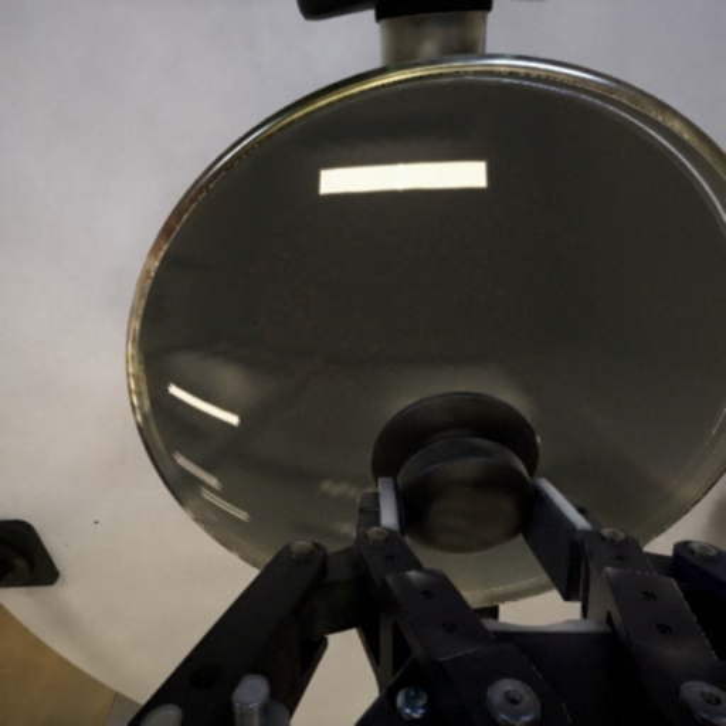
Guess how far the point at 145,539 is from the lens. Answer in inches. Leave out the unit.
16

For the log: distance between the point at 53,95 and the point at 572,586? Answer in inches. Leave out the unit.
12

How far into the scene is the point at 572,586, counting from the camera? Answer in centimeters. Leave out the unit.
13

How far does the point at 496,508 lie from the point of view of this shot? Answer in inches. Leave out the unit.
6

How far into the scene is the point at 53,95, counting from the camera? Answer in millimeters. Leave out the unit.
234

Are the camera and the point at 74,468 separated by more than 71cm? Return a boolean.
false

